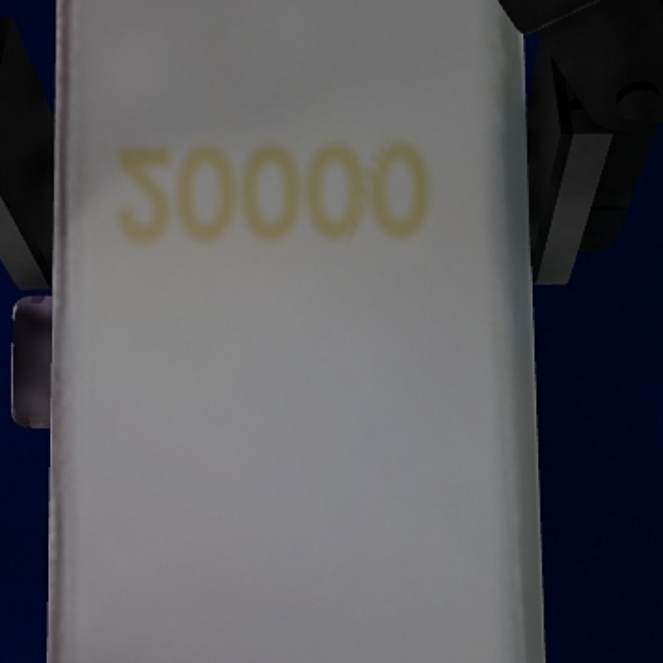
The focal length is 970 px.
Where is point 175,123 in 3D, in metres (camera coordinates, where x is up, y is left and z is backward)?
(0.031, 0.023, -0.147)

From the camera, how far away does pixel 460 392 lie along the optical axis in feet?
0.458

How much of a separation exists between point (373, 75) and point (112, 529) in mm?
77

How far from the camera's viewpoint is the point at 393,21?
0.148 m

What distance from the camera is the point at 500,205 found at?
14.3 centimetres

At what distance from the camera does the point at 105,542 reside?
139 mm

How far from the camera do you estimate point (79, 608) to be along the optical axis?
138 mm

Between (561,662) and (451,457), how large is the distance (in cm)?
17.0

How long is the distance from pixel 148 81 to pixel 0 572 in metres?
0.194

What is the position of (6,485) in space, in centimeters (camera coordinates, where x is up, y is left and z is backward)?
(-4.6, 9.8, -29.5)

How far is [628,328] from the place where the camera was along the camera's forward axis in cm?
29.5

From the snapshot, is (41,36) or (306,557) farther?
(41,36)

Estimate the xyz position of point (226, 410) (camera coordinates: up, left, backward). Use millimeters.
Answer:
(-11, 15, -141)

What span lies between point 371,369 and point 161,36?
59 millimetres

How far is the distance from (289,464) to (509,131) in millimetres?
59

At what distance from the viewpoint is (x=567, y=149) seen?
0.125 metres

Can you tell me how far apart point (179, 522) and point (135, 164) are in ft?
0.174

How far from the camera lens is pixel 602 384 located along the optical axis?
11.50 inches

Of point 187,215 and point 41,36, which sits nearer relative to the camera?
point 187,215

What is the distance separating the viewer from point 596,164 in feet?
0.419

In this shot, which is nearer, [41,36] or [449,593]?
[449,593]
